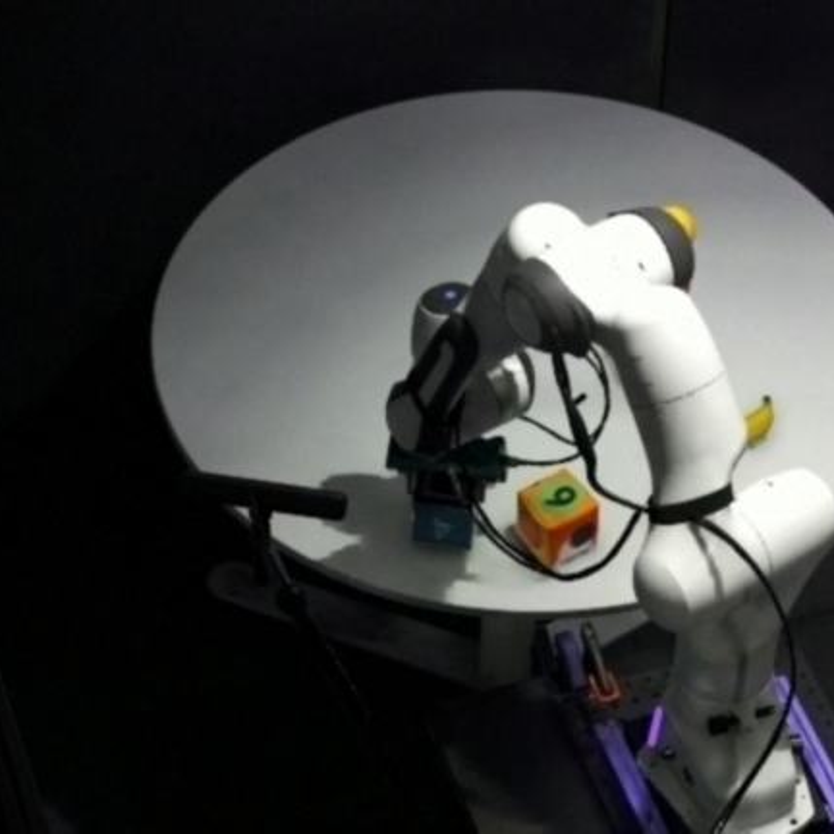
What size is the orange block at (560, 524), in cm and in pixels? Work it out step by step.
True size ≈ 10.3 cm
Opposite edges: (539, 480), (575, 553)
Size in the image = √((575 - 539)² + (553 - 480)²) = 81 px
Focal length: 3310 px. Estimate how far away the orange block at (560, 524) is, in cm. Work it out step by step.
Depth = focal length × true size / size in the image = 3310 × 10.3 / 81 = 420.9 cm
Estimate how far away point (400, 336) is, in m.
4.44
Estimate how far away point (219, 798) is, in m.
4.81
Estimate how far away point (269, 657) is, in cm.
499.2
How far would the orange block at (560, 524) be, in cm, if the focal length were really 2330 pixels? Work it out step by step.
Depth = focal length × true size / size in the image = 2330 × 10.3 / 81 = 296.3 cm
